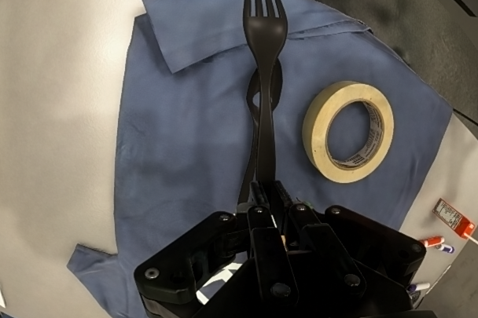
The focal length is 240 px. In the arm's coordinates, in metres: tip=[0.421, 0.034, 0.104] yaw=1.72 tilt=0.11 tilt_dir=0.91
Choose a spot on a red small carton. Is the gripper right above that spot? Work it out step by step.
Red small carton: pixel (448, 212)
Spot straight below the gripper: (242, 148)
Error right in the image ≈ 0.393 m
Error up in the image ≈ -0.121 m
Image right, in the arm's axes = (cos(yaw), sin(yaw)) = (cos(1.72), sin(1.72)) = (-0.149, 0.989)
Image up, in the arm's axes = (-sin(yaw), cos(yaw)) = (-0.989, -0.149)
Move = error right · image right + error up · image up = 0.393 · (-0.149, 0.989) + (-0.121) · (-0.989, -0.149) = (0.061, 0.407) m
New position = tip + move = (0.421, 0.034) + (0.061, 0.407) = (0.482, 0.441) m
Length of the move = √(0.061² + 0.407²) = 0.412 m
Lined up (within 0.02 m)? 0.412 ≥ 0.02, so no
